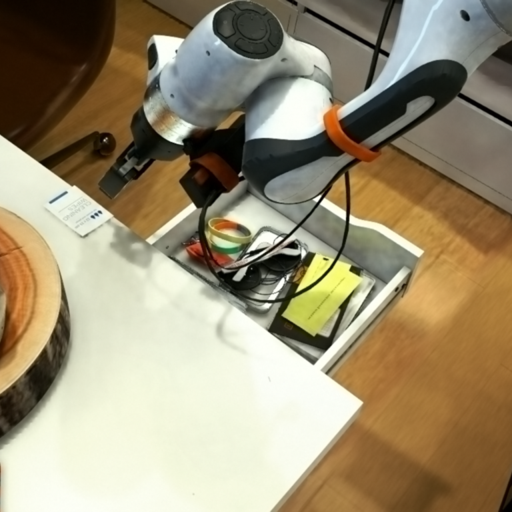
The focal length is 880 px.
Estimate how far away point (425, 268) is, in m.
2.19
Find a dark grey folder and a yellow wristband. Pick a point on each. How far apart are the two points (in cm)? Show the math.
Dark grey folder: at (331, 327), depth ≈ 126.8 cm
Yellow wristband: at (241, 239), depth ≈ 132.4 cm
Offset across the image ≈ 18.4 cm
Depth offset = 132.4 - 126.8 = 5.6 cm
Straight-line distance = √(offset across the image² + depth offset²) = √(18.4² + 5.6²) = 19.2 cm
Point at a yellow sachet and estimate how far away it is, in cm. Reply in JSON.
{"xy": [315, 264], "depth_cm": 133.7}
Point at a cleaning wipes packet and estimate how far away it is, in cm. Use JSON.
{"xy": [86, 218], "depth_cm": 115.8}
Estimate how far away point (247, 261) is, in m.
1.29
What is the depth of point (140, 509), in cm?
92.3
